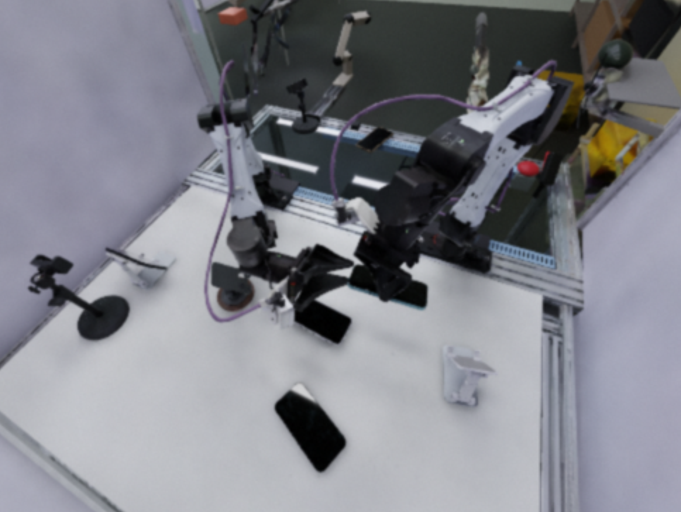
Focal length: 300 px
range to the spot at pixel (95, 2) (centimetres): 62.2
which nearer the spot at pixel (564, 98) vs the spot at pixel (155, 325): spot at pixel (564, 98)
the black phone stand seen at (106, 322) / the white phone stand seen at (460, 382) distance (centimetres): 82.4
Distance (the spot at pixel (381, 198), the spot at pixel (564, 98)) (centimetres): 35.7
the black phone stand seen at (106, 322) distance from lens (centimetres): 71.7
lens-to-spot at pixel (379, 485) distance (centimetres): 55.7
